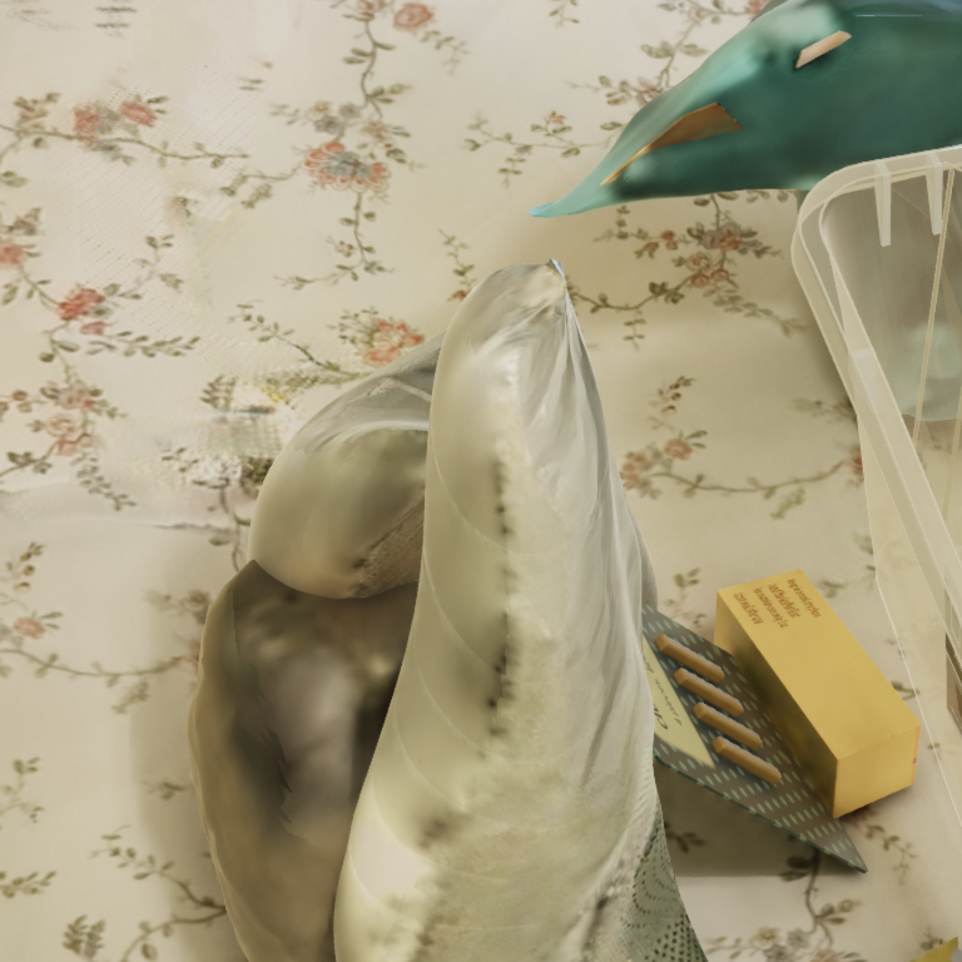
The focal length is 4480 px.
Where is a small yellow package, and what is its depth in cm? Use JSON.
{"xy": [826, 668], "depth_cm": 206.0}
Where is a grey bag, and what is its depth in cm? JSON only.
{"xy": [467, 546], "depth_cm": 179.7}
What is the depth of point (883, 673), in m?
2.125
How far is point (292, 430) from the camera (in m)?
2.198
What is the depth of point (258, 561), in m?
1.968
